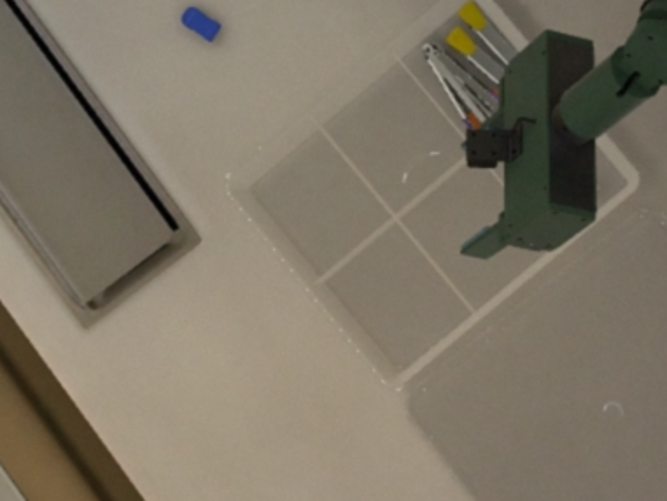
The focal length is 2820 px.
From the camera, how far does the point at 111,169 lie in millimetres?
2628

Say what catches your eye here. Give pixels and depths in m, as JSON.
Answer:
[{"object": "light grey container", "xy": [559, 473], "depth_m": 2.566}]

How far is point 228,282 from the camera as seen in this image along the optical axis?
8.576ft

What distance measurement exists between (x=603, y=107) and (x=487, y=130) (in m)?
0.14

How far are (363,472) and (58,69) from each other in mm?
473

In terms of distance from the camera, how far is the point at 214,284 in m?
2.62

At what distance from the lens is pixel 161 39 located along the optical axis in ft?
8.62

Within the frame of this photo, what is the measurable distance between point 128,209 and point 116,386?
0.17m

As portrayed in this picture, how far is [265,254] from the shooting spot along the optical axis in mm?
2611

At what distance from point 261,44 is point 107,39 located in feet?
0.48

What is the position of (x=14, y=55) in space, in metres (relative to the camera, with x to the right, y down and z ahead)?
(-0.299, -0.183, 2.641)

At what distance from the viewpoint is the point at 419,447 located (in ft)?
8.50

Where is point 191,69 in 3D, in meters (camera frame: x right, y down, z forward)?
(-0.132, -0.169, 2.624)

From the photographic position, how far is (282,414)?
8.545ft

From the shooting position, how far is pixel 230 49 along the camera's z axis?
2.62 m
